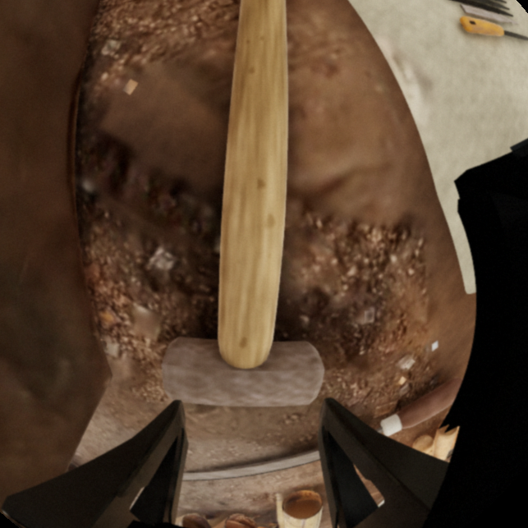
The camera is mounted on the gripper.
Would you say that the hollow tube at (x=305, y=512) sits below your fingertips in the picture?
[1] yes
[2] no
[1]
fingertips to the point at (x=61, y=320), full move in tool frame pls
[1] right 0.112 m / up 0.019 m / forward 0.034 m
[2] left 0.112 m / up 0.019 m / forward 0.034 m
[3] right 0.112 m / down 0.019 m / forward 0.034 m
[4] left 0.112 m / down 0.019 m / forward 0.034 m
[2]
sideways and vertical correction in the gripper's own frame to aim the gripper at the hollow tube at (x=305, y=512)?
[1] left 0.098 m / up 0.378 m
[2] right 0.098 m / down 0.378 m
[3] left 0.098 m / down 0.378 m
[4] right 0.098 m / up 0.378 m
[2]
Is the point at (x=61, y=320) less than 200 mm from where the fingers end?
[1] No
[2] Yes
[2]
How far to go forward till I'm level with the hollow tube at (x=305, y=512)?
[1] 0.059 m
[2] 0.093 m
[1]
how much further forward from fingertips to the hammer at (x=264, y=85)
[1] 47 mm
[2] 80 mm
[1]
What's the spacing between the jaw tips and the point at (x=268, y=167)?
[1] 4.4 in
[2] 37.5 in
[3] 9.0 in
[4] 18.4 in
[1]
